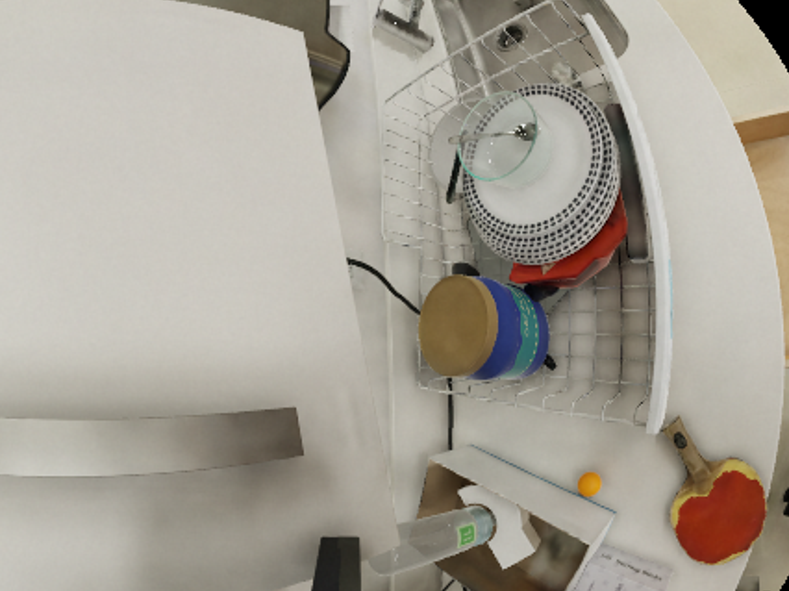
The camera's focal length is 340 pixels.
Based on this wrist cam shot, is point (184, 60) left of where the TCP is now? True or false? true
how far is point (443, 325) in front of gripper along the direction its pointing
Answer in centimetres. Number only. 40.5
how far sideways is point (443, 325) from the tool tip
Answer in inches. right by 5.2
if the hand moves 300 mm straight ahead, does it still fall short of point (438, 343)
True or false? true
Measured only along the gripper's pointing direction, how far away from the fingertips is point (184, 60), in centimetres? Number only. 3.7
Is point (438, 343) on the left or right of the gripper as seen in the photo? right
